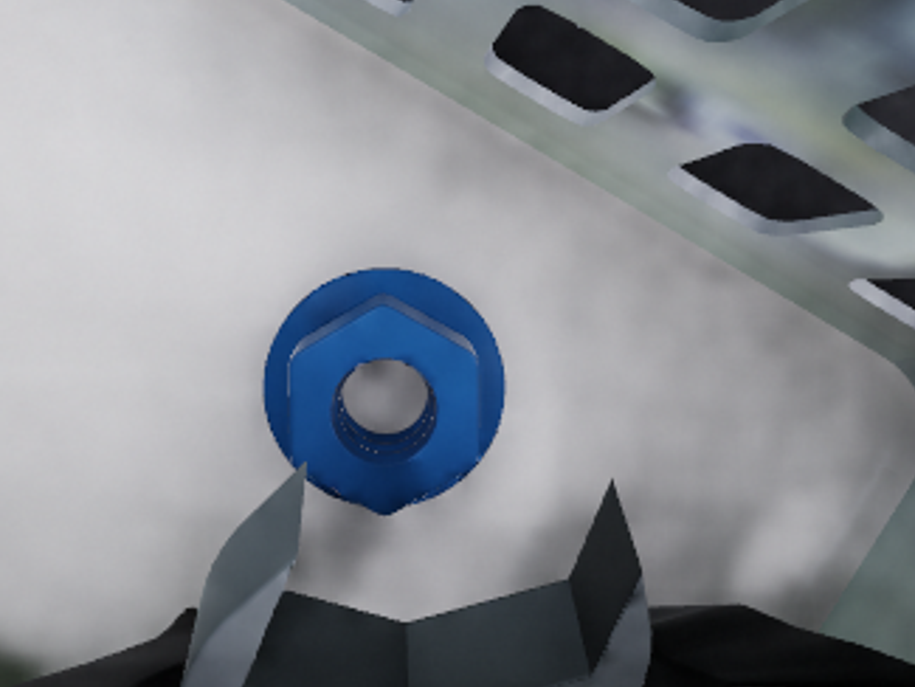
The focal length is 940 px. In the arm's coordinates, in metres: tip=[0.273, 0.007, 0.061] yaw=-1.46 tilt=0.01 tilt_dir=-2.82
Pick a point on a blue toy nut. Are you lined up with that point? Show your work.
Blue toy nut: at (381, 316)
Spot straight below the gripper: (397, 507)
Gap right in the image ~ -0.002 m
Gap up in the image ~ 0.028 m
Image right, in the arm's axes = (cos(yaw), sin(yaw)) = (cos(-1.46), sin(-1.46)) = (0.111, -0.994)
Image up, in the arm's axes = (-sin(yaw), cos(yaw)) = (0.994, 0.111)
Move = gap right * image right + gap up * image up = -0.002 * (0.111, -0.994) + 0.028 * (0.994, 0.111) = (0.028, 0.005) m
Goal = tip + move = (0.273, 0.007) + (0.028, 0.005) = (0.301, 0.012) m
Length of the move = sqrt(0.028**2 + 0.005**2) = 0.028 m
Lined up (within 0.02 m)? 0.028 >= 0.02, so no
